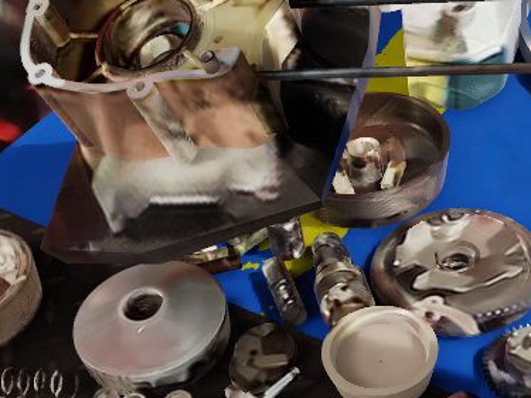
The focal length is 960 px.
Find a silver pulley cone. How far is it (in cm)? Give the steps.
Position in the image: (139, 306)
Edges: (83, 363), (225, 293)
Apparent span = sqrt((225 - 83)**2 + (363 - 293)**2) = 158 px
Real span ~ 10.9 cm
Depth = focal length * real span / apparent span = 960 * 10.9 / 158 = 66.2 cm
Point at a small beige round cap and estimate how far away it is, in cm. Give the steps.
Position in the image: (387, 374)
Edges: (323, 345), (434, 365)
Apparent span = sqrt((434 - 323)**2 + (365 - 345)**2) = 113 px
Real span ~ 7.5 cm
Depth = focal length * real span / apparent span = 960 * 7.5 / 113 = 63.7 cm
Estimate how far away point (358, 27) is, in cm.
60.2
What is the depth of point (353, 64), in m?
0.58
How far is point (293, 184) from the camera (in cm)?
53.1
